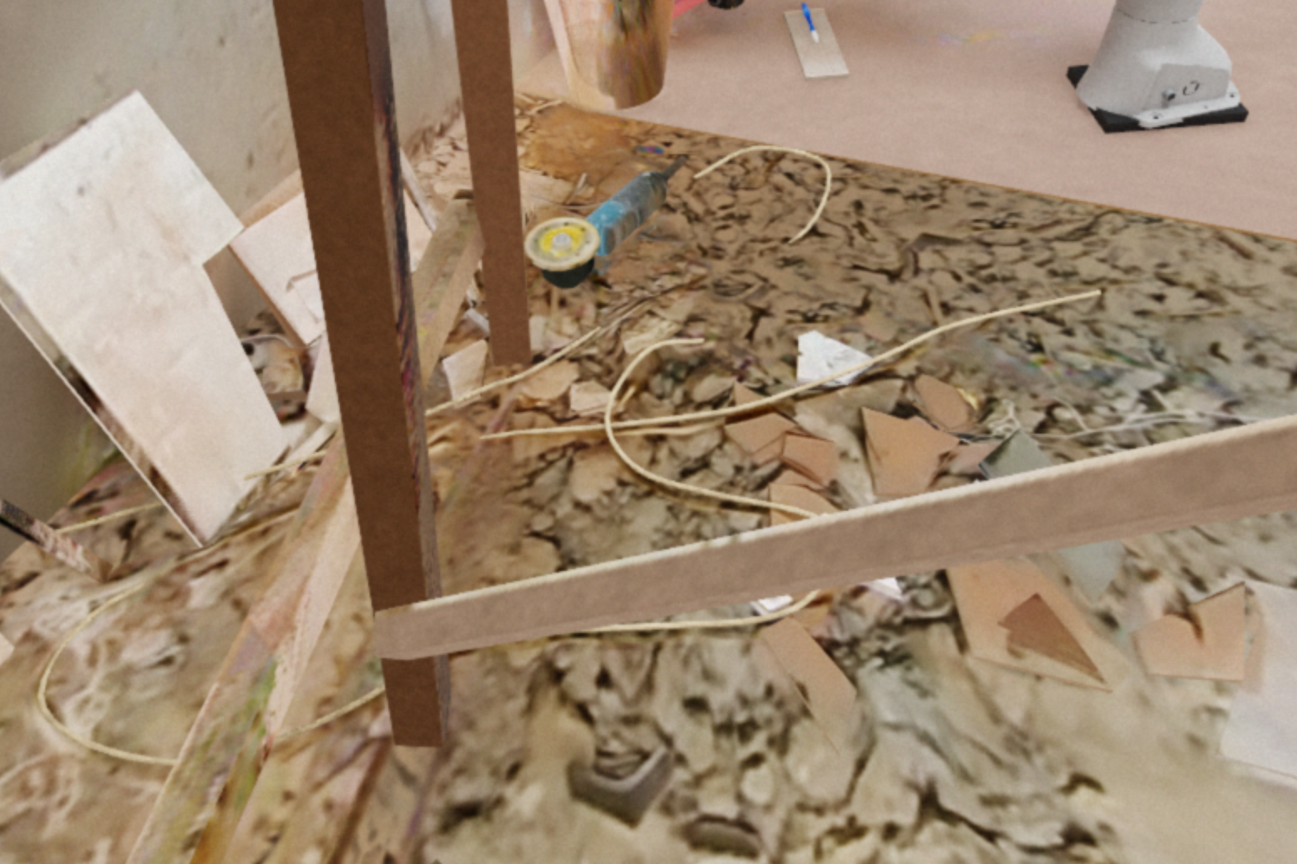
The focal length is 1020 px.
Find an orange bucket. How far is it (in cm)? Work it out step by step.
Pixel: (626, 17)
Opposite edges: (544, 2), (670, 24)
Span in pixels = sqrt((670 - 544)^2 + (24 - 2)^2) = 128 px
True span ≈ 20.0 cm
Depth = focal length * true span / span in pixels = 1020 * 20.0 / 128 = 159.4 cm
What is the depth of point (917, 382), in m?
1.21
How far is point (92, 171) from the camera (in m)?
1.05
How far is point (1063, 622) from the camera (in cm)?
97.5
